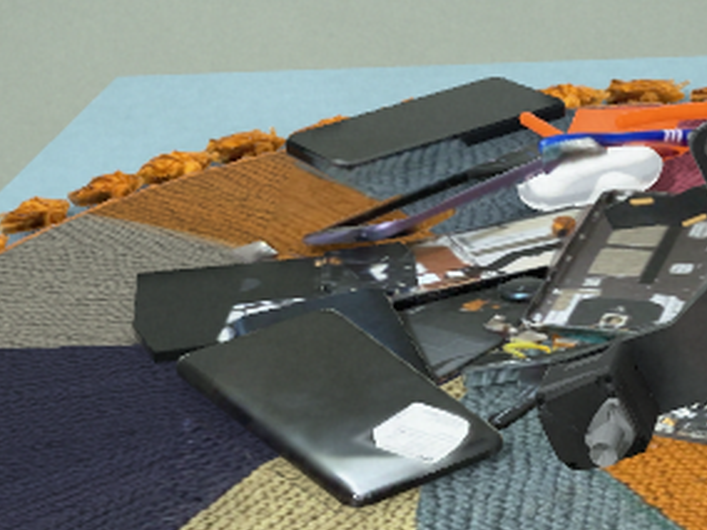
The distance from the camera to the black phone component at (655,212) comes out to 765mm.
Between the black glossy phone at (399,429) and point (596,155), the one that lies farther from the camera is point (596,155).
Of point (270,384) and point (362,182), the shallower in depth is point (270,384).
Between point (113,180) and point (536,327), the more distant from the lens is point (113,180).
The estimated depth of point (611,267) from the camera is 997mm.
The Euclidean distance from the black glossy phone at (399,429) to the black phone component at (655,212) measures 146mm.
The camera is separated from point (568,436) by 613mm.
A string stretched from point (611,267) to point (362,182) would measure 197mm.
